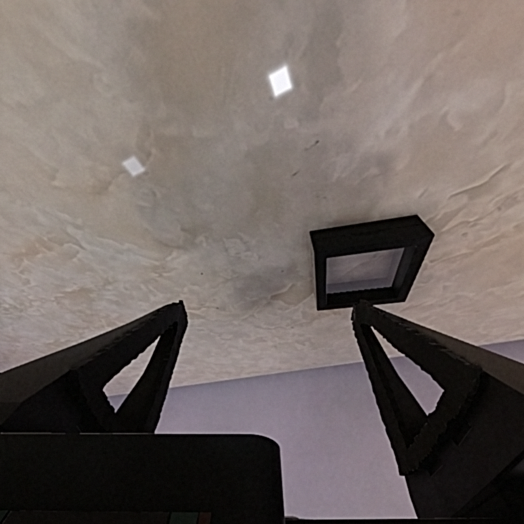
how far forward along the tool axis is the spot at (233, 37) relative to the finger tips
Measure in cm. approximately 2.4 cm
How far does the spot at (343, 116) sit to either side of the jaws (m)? 0.036 m to the right
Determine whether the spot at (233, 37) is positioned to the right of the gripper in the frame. no
